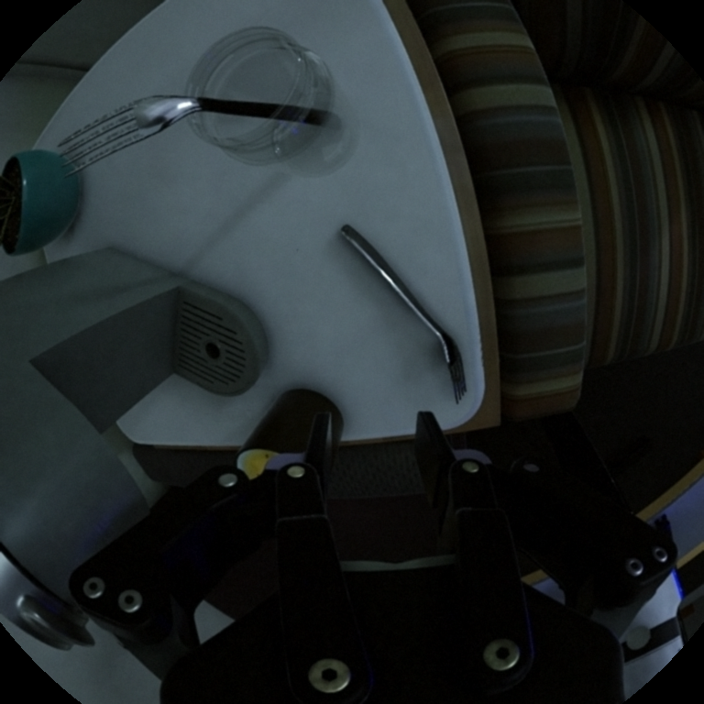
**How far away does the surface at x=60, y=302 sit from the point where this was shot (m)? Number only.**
0.167

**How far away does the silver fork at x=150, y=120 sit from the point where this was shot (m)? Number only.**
0.090

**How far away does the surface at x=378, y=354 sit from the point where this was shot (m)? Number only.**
0.286

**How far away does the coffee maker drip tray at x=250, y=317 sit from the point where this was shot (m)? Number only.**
0.277

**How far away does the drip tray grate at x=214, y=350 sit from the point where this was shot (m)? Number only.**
0.299

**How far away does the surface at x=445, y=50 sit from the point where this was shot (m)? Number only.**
0.191

